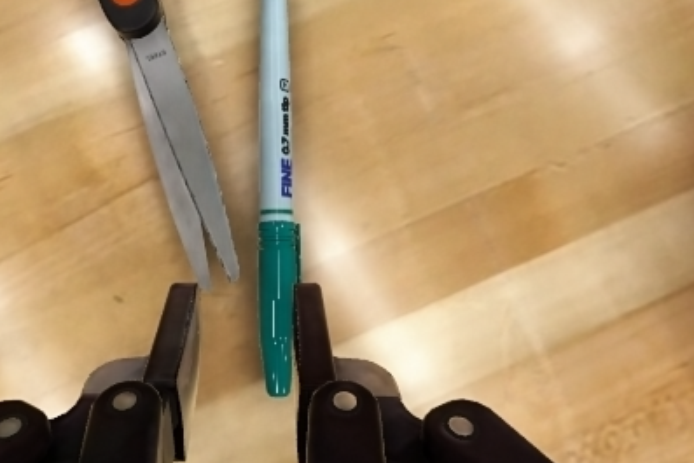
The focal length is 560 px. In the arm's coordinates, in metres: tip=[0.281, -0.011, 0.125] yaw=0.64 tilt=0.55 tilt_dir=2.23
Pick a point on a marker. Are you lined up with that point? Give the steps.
Marker: pixel (270, 91)
Going straight down, the gripper lands at: (251, 301)
Gap right in the image ≈ 0.006 m
Gap up in the image ≈ 0.067 m
Image right, in the arm's axes = (cos(yaw), sin(yaw)) = (cos(0.64), sin(0.64)) = (0.802, 0.597)
Image up, in the arm's axes = (-sin(yaw), cos(yaw)) = (-0.597, 0.802)
Move = gap right × image right + gap up × image up = 0.006 × (0.802, 0.597) + 0.067 × (-0.597, 0.802) = (-0.035, 0.057) m
New position = tip + move = (0.281, -0.011) + (-0.035, 0.057) = (0.246, 0.046) m
Distance to move = √((-0.035)² + 0.057²) = 0.067 m
Lined up (within 0.02 m)? 0.067 ≥ 0.02, so no
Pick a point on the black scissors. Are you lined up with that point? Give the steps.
Black scissors: pixel (142, 0)
Going straight down, the gripper lands at: (251, 301)
Gap right in the image ≈ -0.036 m
Gap up in the image ≈ 0.096 m
Image right, in the arm's axes = (cos(yaw), sin(yaw)) = (cos(0.64), sin(0.64)) = (0.802, 0.597)
Image up, in the arm's axes = (-sin(yaw), cos(yaw)) = (-0.597, 0.802)
Move = gap right × image right + gap up × image up = -0.036 × (0.802, 0.597) + 0.096 × (-0.597, 0.802) = (-0.086, 0.056) m
New position = tip + move = (0.281, -0.011) + (-0.086, 0.056) = (0.195, 0.045) m
Distance to move = √((-0.086)² + 0.056²) = 0.103 m
Lined up (within 0.02 m)? 0.103 ≥ 0.02, so no
